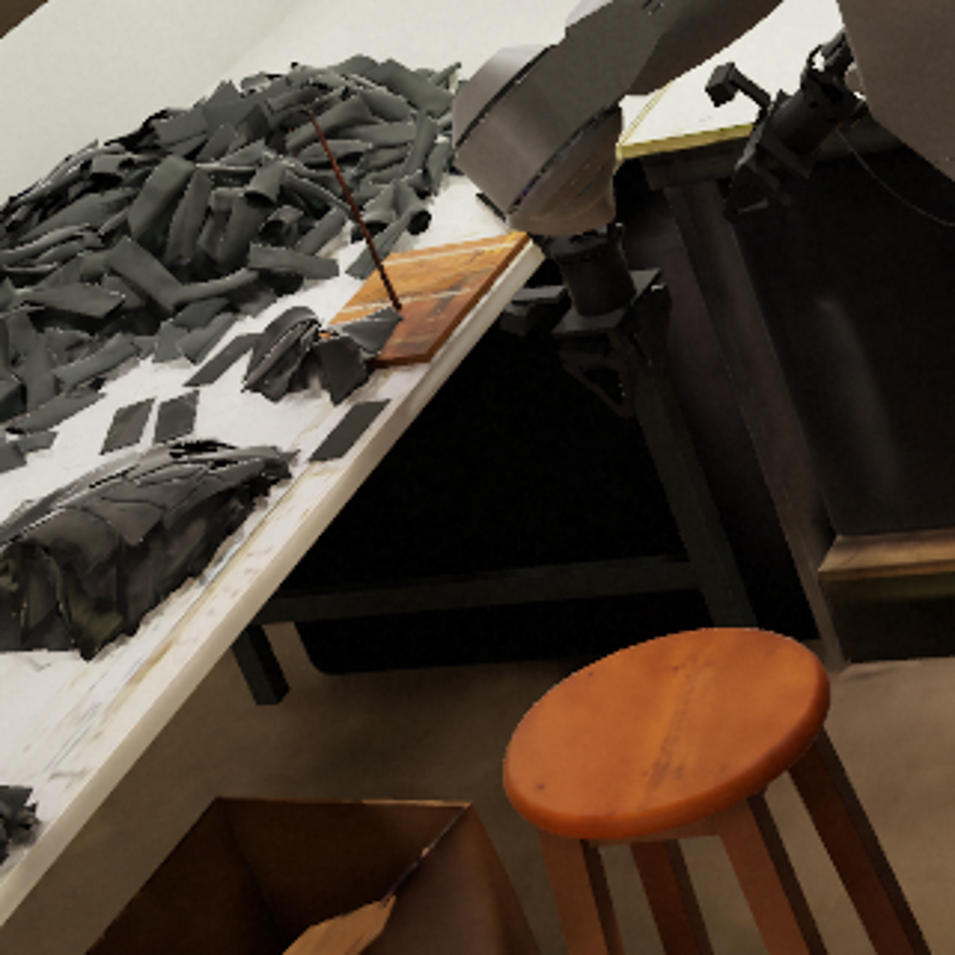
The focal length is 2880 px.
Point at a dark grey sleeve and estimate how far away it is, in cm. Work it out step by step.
Position in the image: (313, 266)
Opposite edges: (250, 256), (338, 269)
Size in the image = √((338 - 250)² + (269 - 256)²) = 89 px
True size ≈ 10.3 cm
Distance = focal length × true size / size in the image = 2880 × 10.3 / 89 = 333.3 cm
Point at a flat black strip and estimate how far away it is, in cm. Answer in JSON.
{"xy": [349, 429], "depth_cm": 285.6}
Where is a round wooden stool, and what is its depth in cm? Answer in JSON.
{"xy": [664, 745], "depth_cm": 243.8}
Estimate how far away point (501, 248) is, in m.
3.113
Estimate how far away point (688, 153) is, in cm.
326.5
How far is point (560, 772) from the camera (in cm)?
246.5
